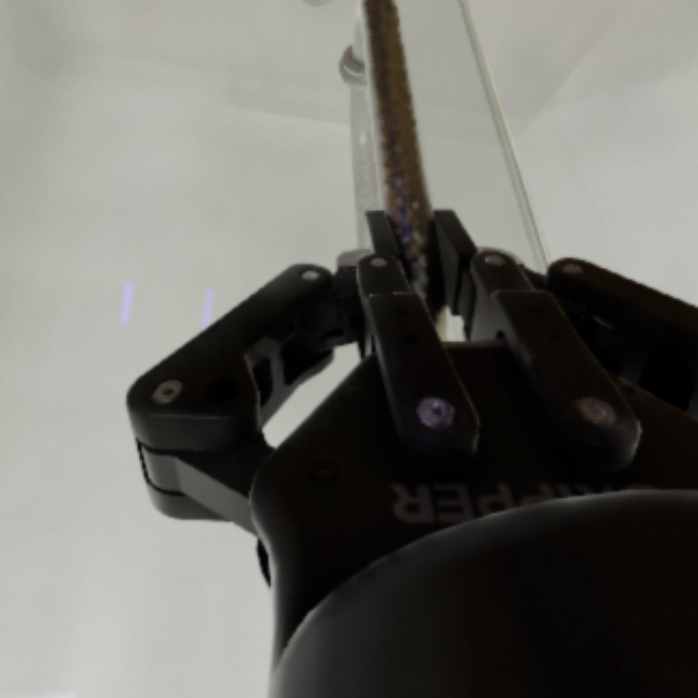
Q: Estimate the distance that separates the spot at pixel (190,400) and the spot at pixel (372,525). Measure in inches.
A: 1.4 inches
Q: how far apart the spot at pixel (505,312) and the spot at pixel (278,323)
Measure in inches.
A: 1.9 inches
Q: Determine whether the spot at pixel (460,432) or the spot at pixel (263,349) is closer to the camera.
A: The spot at pixel (460,432)
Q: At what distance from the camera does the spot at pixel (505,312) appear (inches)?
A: 3.9 inches
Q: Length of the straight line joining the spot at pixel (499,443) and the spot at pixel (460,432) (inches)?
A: 0.4 inches
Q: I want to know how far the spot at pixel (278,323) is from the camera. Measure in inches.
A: 4.1 inches
